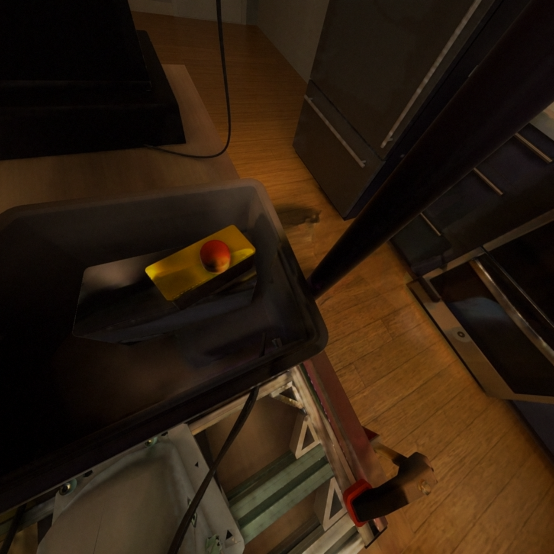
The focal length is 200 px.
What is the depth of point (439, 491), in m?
0.957
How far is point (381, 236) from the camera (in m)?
0.144
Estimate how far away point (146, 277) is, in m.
0.242
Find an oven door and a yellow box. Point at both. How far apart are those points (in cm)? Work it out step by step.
Oven door: pixel (456, 299), depth ≈ 111.8 cm
Yellow box: pixel (186, 285), depth ≈ 20.3 cm
Gap across the image ≈ 108.3 cm
Depth gap = 111.8 - 20.3 = 91.5 cm
Total distance = sqrt(gap across the image^2 + depth gap^2) = sqrt(108.3^2 + 91.5^2) = 141.8 cm
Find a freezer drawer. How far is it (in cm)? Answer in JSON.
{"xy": [358, 154], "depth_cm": 122.4}
